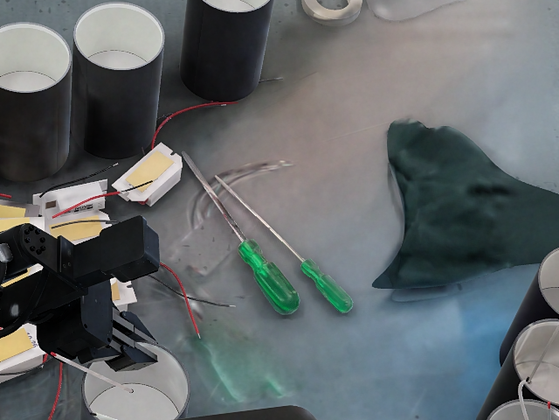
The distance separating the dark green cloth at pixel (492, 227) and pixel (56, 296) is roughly 0.65 metres.
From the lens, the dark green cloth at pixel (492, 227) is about 1.84 metres away.
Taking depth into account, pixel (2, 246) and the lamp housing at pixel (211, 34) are 0.59 metres apart.
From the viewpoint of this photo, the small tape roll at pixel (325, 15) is 2.01 metres away.
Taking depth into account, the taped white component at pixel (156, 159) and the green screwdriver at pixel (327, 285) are 0.26 metres apart.
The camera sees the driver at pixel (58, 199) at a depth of 1.75 metres.
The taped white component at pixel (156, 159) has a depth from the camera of 1.82 metres.
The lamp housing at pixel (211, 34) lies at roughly 1.82 metres from the camera.
